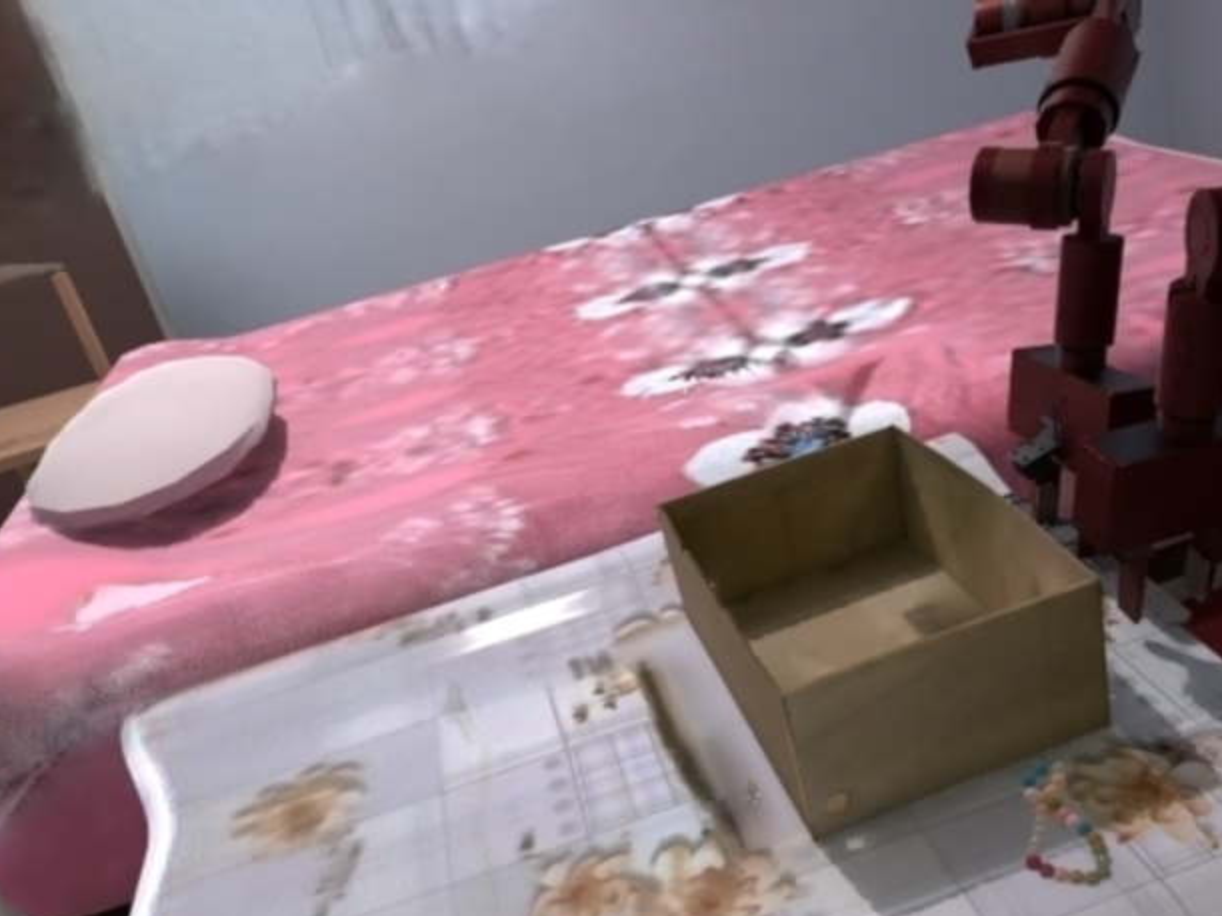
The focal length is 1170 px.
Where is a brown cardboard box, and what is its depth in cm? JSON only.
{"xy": [845, 609], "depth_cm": 100.9}
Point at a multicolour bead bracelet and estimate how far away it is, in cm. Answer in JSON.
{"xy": [1043, 797], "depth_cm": 75.2}
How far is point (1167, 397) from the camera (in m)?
0.782
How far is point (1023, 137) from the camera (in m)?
2.309
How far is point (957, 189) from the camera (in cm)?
214.1
